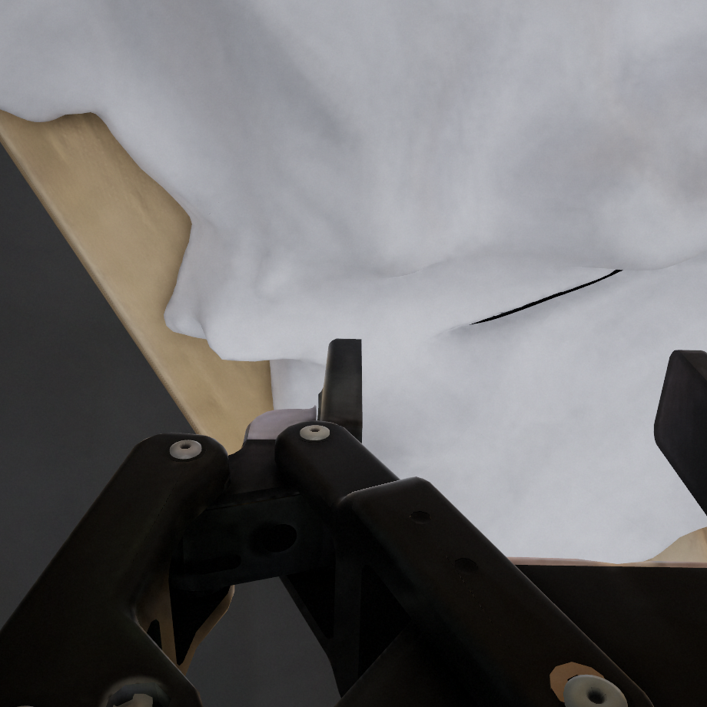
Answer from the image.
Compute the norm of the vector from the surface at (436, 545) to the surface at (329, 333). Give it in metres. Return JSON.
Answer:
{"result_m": 0.212}
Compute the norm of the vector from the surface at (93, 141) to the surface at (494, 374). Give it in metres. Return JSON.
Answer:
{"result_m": 0.183}
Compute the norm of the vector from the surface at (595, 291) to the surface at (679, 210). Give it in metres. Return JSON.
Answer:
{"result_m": 0.078}
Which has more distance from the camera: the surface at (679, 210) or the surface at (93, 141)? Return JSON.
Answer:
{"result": "surface at (93, 141)"}
